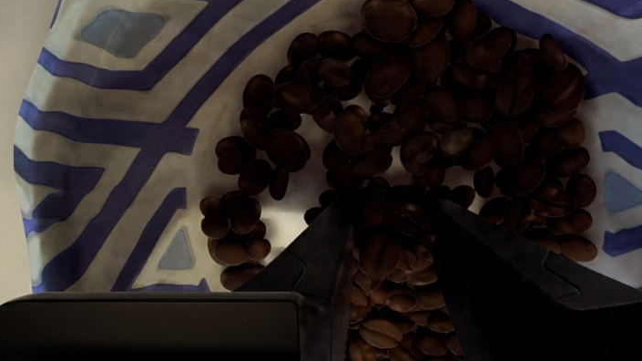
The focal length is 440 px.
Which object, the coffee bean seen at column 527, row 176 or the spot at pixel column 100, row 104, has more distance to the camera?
The coffee bean seen at column 527, row 176
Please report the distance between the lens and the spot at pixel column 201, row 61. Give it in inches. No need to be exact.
4 inches
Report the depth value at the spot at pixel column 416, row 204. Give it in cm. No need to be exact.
11 centimeters
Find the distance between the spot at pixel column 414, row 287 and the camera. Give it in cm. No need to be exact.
12 centimeters
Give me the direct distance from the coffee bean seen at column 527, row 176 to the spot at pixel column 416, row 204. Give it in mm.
27 millimeters
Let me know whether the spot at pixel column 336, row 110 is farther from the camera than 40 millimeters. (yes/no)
Yes
